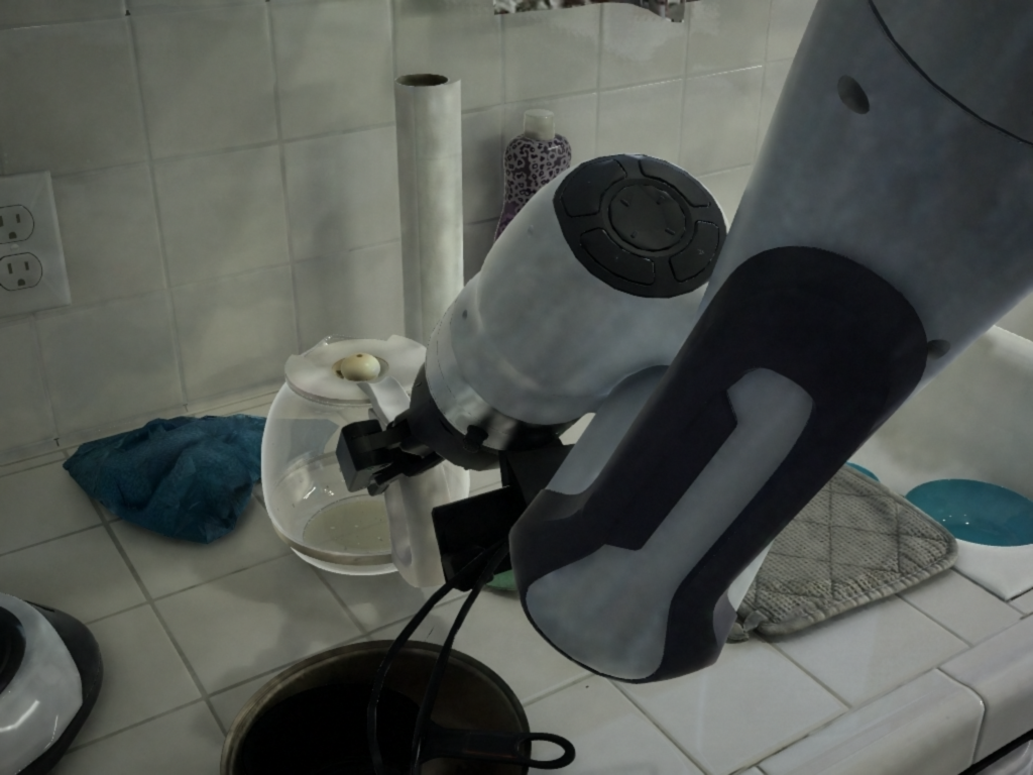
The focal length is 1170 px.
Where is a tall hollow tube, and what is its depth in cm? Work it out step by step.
Location: (429, 116)
Opposite edges: (400, 211), (461, 210)
Size in pixels = √((461 − 400)² + (211 − 210)²) = 61 px
Actual size ≈ 5.3 cm
Distance = focal length × actual size / size in pixels = 1170 × 5.3 / 61 = 101.7 cm
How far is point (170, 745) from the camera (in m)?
0.693
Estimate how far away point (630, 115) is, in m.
1.190
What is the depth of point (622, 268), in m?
0.449
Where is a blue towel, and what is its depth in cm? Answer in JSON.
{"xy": [173, 476], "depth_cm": 88.1}
